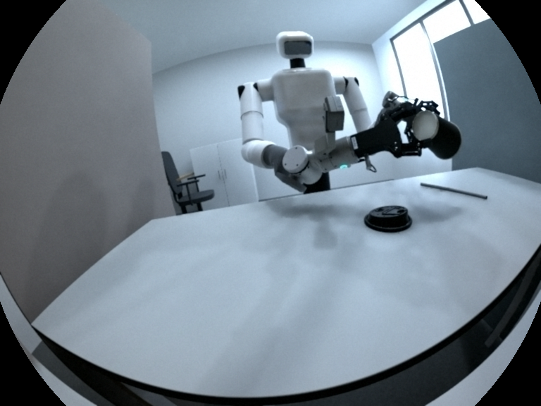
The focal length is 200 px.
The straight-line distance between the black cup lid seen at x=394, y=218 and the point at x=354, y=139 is 16.8 cm.
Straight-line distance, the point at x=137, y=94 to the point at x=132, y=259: 56.1 cm.
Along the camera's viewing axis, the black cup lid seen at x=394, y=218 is 26.6 cm out.
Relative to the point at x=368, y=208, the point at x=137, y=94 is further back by 12.9 cm.
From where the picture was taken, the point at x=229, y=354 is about 12.6 cm away.
